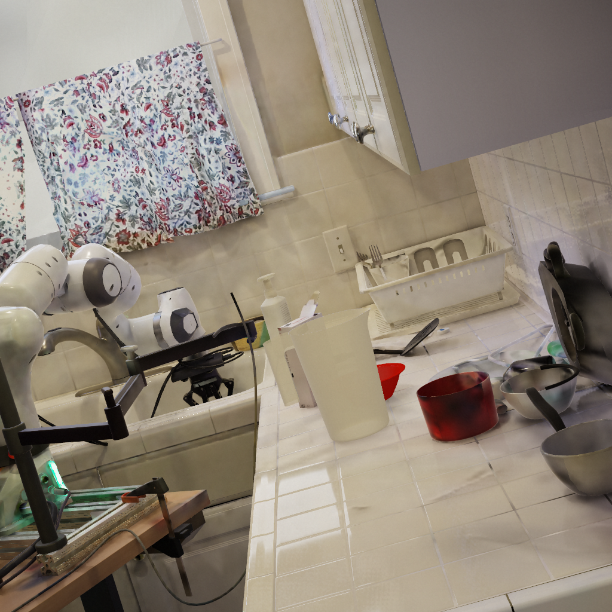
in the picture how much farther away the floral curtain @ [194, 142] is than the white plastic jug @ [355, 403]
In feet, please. 3.4
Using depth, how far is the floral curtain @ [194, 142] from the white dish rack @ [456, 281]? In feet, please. 2.5
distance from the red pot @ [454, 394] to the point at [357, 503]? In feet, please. 0.8
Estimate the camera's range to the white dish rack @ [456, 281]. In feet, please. 9.4
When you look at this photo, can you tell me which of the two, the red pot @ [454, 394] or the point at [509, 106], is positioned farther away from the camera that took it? red pot @ [454, 394]
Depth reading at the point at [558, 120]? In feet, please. 4.3
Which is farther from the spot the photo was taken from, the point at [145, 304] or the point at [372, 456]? point at [145, 304]
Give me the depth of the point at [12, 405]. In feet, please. 6.8
